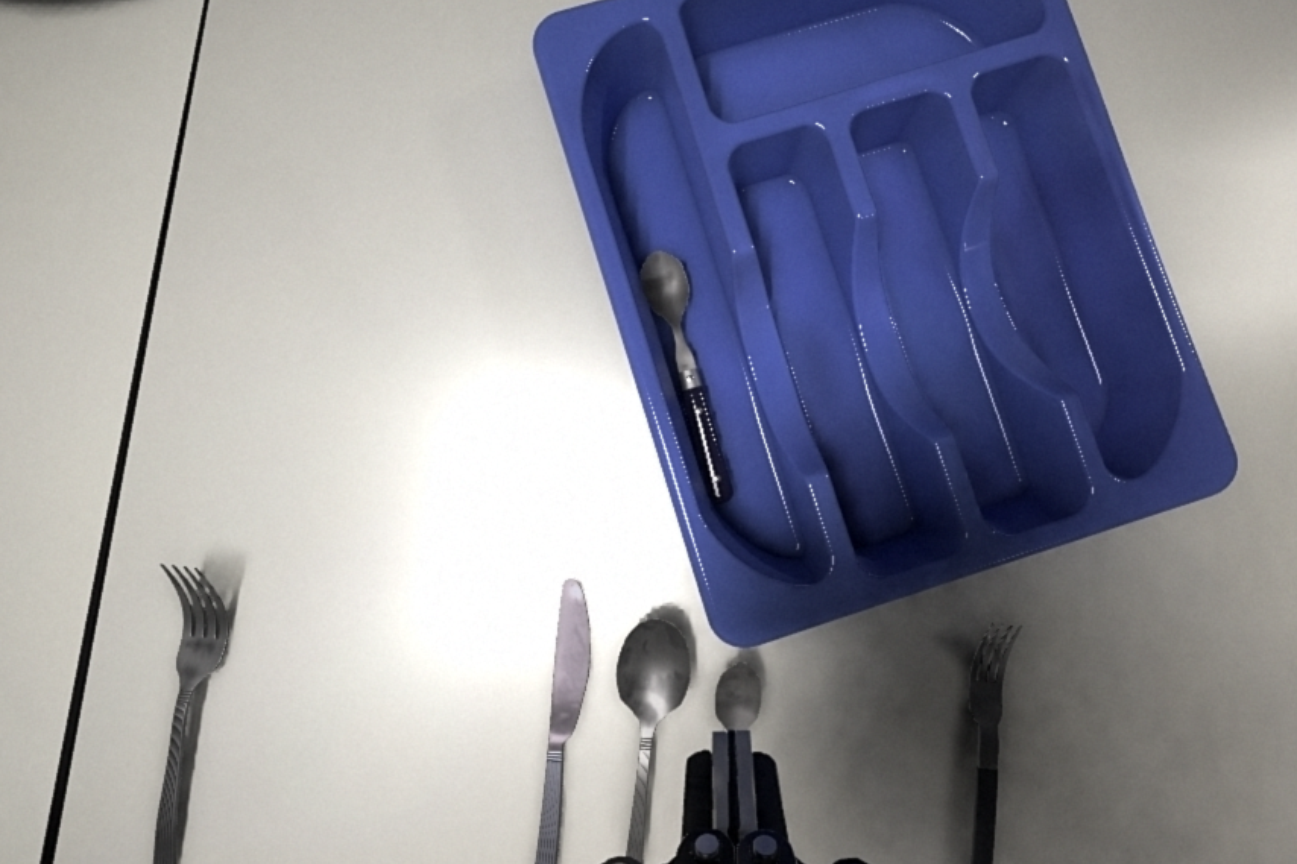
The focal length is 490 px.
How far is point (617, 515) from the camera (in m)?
0.284
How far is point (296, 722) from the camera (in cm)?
27.4
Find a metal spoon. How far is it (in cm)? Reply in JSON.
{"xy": [746, 699], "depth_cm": 27.6}
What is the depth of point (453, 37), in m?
0.300
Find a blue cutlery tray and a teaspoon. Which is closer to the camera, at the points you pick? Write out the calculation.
Blue cutlery tray: pixel (839, 135), depth ≈ 25.4 cm
Teaspoon: pixel (670, 292), depth ≈ 28.9 cm
Depths: 25.4 < 28.9
Closer to the camera: blue cutlery tray
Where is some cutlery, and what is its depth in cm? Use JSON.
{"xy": [577, 655], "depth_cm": 27.6}
